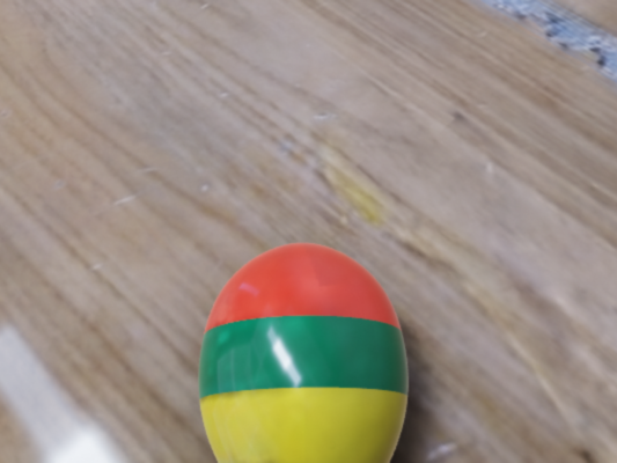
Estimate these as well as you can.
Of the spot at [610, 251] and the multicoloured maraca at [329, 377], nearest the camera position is the multicoloured maraca at [329, 377].
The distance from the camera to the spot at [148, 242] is 228 millimetres.
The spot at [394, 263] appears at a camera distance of 221 millimetres.
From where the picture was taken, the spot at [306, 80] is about 262 millimetres away.
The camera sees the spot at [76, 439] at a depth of 196 millimetres.
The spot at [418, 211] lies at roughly 230 millimetres from the camera.
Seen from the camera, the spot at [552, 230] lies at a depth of 224 millimetres.
